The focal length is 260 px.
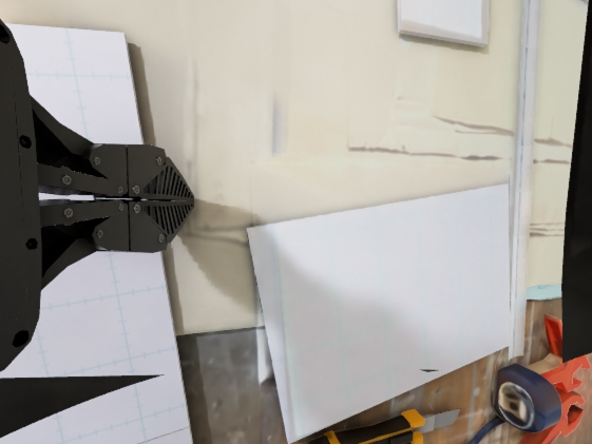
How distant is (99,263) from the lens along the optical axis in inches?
7.32

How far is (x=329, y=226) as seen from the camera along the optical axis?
23.8 centimetres

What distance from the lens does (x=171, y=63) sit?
0.20m

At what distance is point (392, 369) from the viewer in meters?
0.27

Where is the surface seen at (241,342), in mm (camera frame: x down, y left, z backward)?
(108, 49, -234)

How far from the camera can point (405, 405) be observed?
0.30 meters

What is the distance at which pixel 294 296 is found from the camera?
0.765 feet

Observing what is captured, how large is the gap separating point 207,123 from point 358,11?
17.0 centimetres

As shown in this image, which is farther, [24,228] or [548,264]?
[548,264]

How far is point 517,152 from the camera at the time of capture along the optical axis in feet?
0.99

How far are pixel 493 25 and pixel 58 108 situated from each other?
1.335ft

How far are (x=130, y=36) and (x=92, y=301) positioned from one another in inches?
7.38

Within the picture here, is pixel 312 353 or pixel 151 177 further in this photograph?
pixel 312 353

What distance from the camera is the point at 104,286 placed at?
18.8cm

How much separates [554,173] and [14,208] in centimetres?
48.3

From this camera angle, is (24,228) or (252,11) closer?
(24,228)

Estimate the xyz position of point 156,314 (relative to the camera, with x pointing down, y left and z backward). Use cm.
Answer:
(7.1, 10.5, -19.9)
